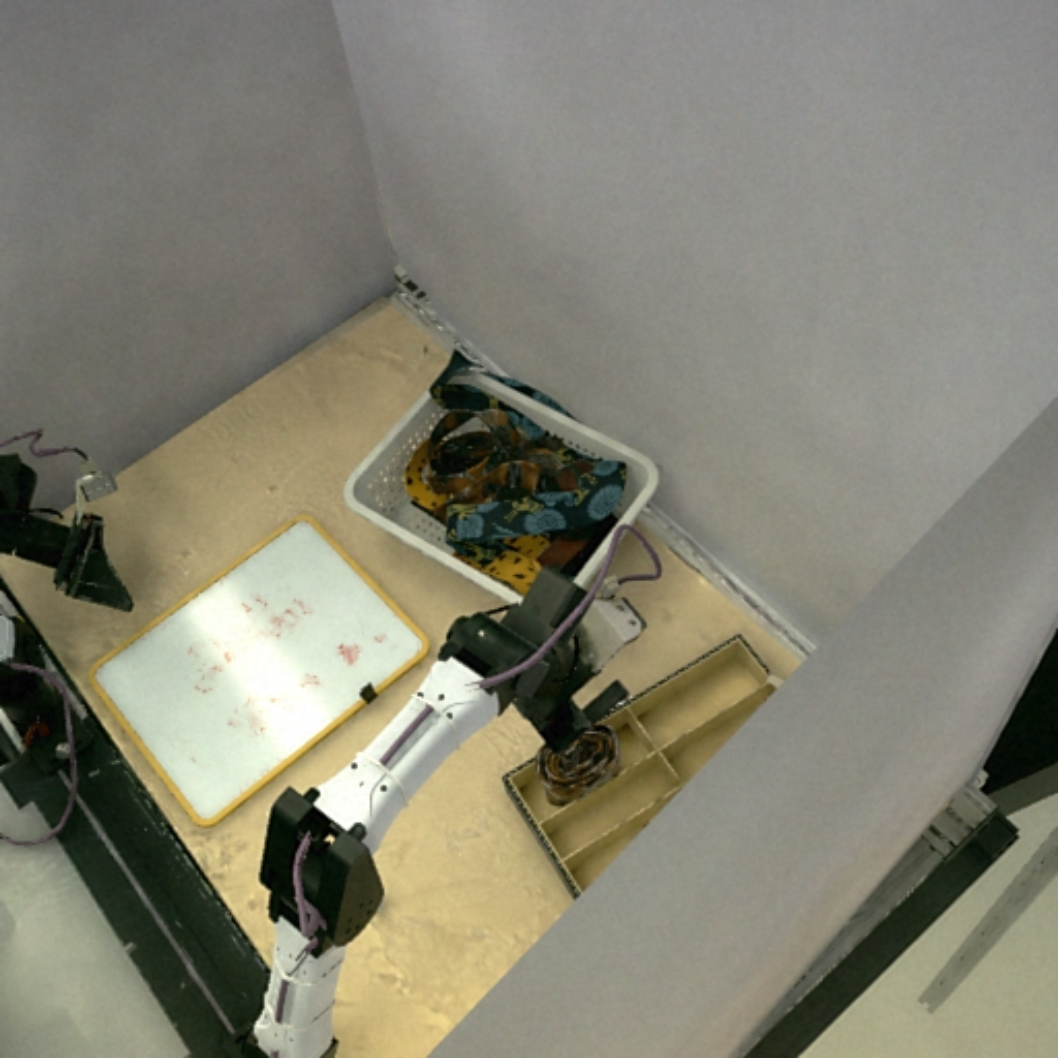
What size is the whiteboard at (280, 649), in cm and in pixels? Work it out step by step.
Physical size ≈ 36.0 cm
Endpoints: (142, 754), (373, 580)
Size in pixels = sqrt((373 - 142)^2 + (754 - 580)^2) = 289 px
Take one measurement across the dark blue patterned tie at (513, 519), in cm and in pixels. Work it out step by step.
Physical size ≈ 24.6 cm
Endpoints: (454, 551), (623, 460)
Size in pixels = sqrt((623 - 454)^2 + (551 - 460)^2) = 192 px
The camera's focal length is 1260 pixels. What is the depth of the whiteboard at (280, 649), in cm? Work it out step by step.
Depth = focal length * physical size / size in pixels = 1260 * 36.0 / 289 = 157.0 cm
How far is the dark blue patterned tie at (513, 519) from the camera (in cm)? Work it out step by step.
Depth = focal length * physical size / size in pixels = 1260 * 24.6 / 192 = 161.4 cm
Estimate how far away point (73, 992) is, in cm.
141.5
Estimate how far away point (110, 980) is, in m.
1.42
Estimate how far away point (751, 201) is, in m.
1.13
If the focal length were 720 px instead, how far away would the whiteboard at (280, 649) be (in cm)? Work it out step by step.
Depth = focal length * physical size / size in pixels = 720 * 36.0 / 289 = 89.7 cm
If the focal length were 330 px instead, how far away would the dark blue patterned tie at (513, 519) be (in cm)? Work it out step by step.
Depth = focal length * physical size / size in pixels = 330 * 24.6 / 192 = 42.3 cm
